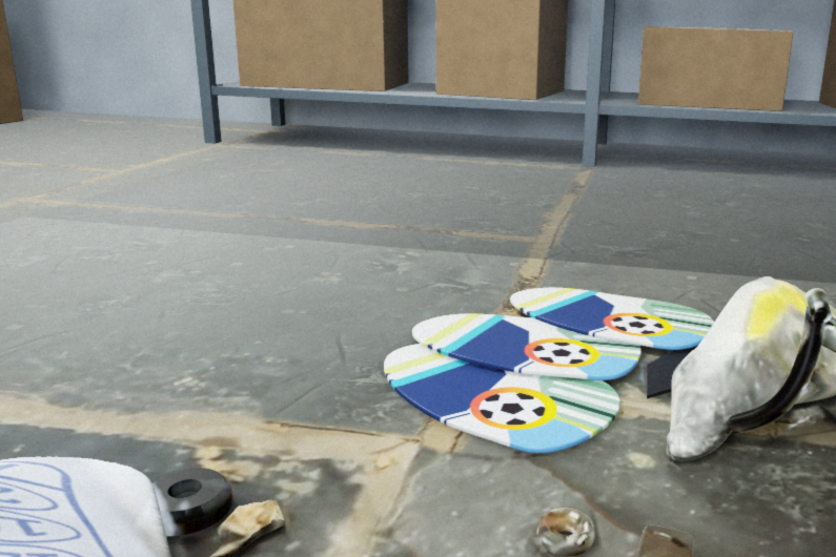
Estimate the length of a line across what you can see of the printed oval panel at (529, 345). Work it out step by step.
True size ~ 26.6 cm
Endpoints: (412, 329), (638, 361)
Size in pixels = sqrt((638 - 412)**2 + (361 - 329)**2) = 228 px
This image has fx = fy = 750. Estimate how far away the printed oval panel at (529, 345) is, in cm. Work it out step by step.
Distance = focal length * true size / size in pixels = 750 * 26.6 / 228 = 87.5 cm
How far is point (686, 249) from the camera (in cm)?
129.0
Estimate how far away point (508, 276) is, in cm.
112.6
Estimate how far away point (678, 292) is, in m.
1.081
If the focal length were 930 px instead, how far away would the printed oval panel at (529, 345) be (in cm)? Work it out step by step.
Distance = focal length * true size / size in pixels = 930 * 26.6 / 228 = 108.5 cm
